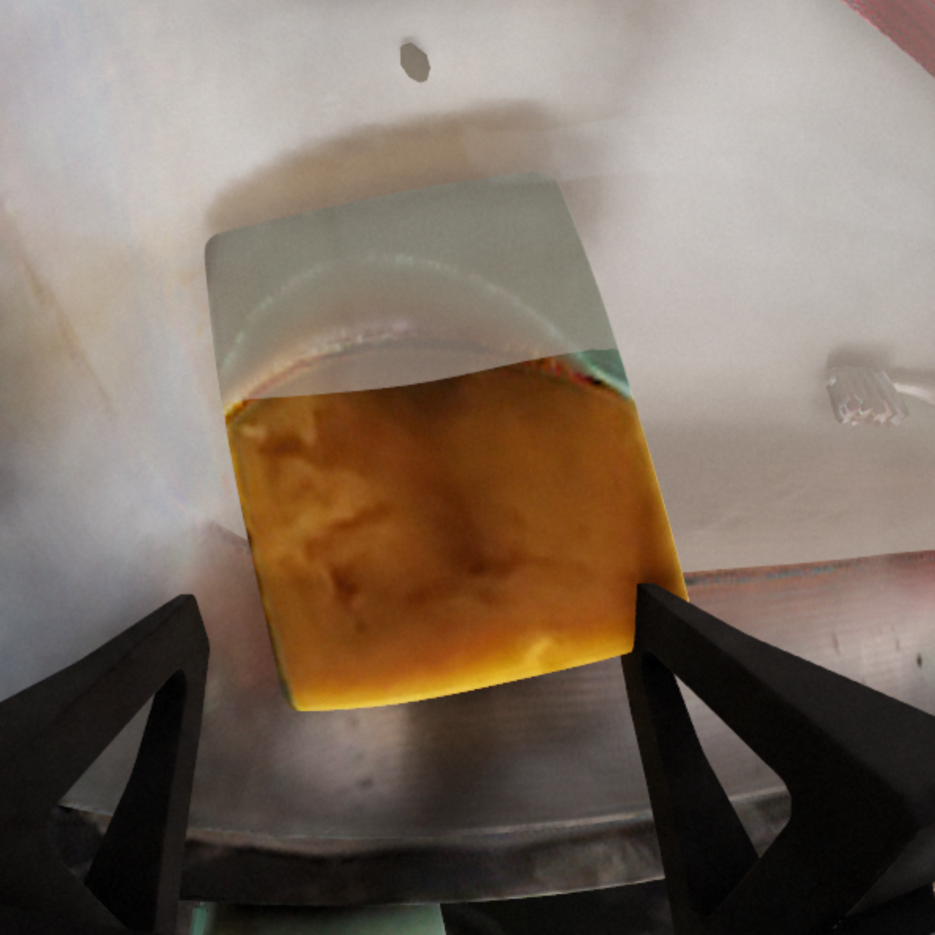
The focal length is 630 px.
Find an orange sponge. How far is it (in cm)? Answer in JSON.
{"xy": [369, 595], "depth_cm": 11.5}
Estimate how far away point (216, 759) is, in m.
0.152
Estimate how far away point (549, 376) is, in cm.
10.7
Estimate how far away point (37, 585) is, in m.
0.104
